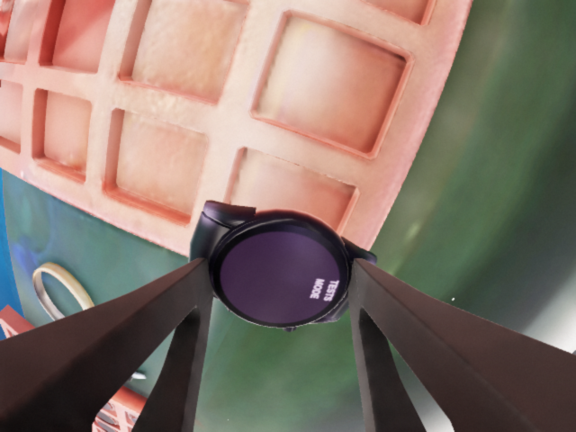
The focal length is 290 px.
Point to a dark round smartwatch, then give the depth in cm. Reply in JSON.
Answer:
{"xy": [310, 274], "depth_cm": 8.1}

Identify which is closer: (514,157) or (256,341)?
(514,157)

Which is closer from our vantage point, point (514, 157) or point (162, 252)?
point (514, 157)

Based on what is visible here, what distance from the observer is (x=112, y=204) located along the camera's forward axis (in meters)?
0.141

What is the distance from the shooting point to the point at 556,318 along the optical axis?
17.5 cm

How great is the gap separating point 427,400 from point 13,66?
0.436 m

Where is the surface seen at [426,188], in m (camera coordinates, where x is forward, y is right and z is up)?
(0.151, 0.077, 0.015)

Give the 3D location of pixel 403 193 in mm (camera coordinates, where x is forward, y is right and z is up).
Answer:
(153, 64, 13)

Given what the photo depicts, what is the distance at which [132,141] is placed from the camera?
0.138m

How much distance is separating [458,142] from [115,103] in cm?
17.7

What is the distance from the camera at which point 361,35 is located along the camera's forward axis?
3.99 inches

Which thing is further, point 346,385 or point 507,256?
point 346,385

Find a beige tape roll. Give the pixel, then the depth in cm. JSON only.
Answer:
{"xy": [83, 299], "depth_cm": 20.6}

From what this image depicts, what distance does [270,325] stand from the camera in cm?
9.1

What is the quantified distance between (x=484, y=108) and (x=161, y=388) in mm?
184

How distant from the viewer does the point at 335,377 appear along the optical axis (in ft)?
0.729

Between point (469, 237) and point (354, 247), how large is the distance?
12.0 centimetres

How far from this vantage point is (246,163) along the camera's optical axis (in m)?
0.136

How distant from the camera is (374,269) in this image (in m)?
0.069
